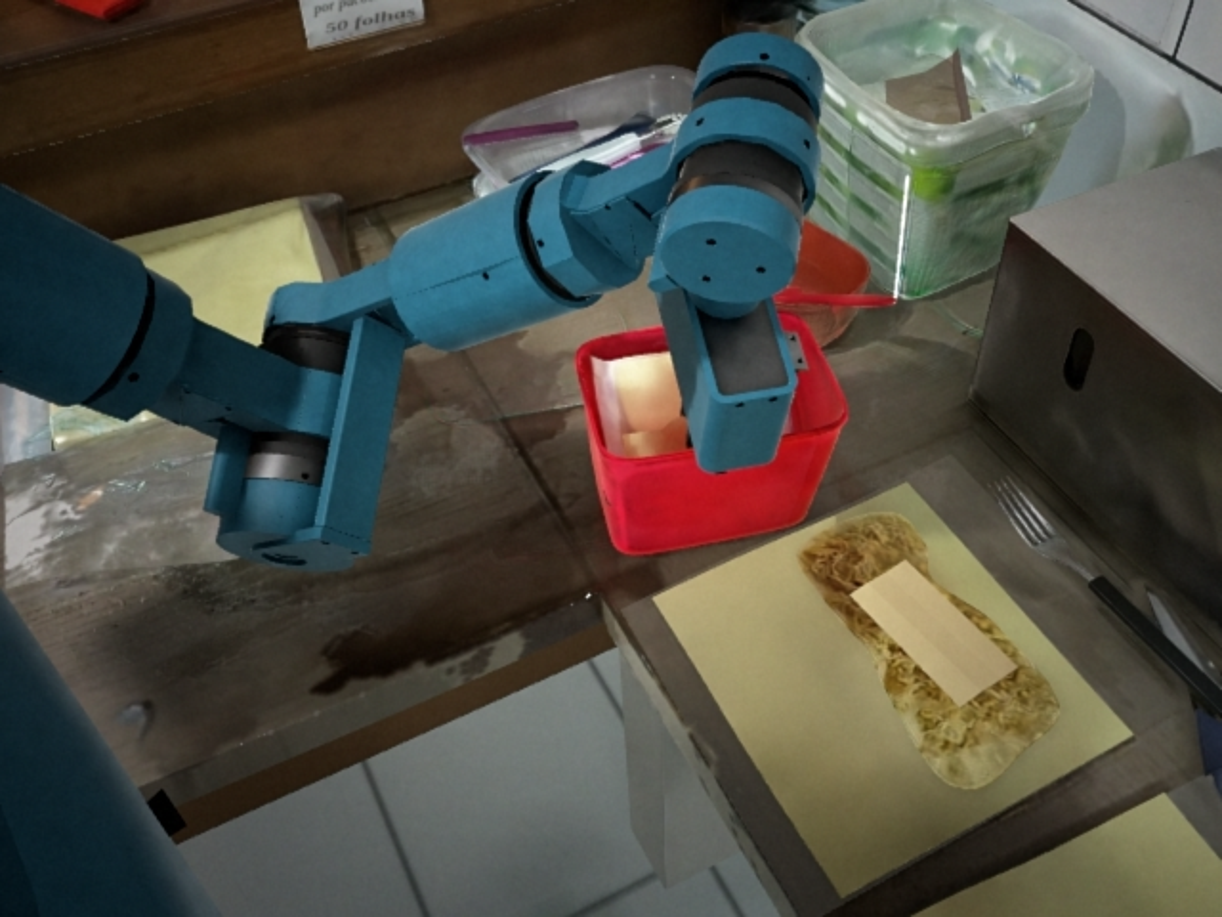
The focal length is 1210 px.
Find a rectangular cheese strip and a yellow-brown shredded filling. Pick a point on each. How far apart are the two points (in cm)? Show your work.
Rectangular cheese strip: at (942, 650), depth ≈ 75.7 cm
Yellow-brown shredded filling: at (1018, 715), depth ≈ 72.8 cm
Difference across the image ≈ 5.2 cm
Depth difference = 75.7 - 72.8 = 2.9 cm
Straight-line distance = sqrt(difference across the image^2 + depth difference^2) = sqrt(5.2^2 + 2.9^2) = 6.0 cm
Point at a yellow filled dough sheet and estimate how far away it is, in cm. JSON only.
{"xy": [812, 757], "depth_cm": 72.6}
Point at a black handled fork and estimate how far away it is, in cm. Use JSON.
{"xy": [1156, 642], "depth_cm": 75.9}
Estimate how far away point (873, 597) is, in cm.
78.8
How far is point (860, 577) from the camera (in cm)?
80.4
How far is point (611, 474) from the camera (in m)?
0.758
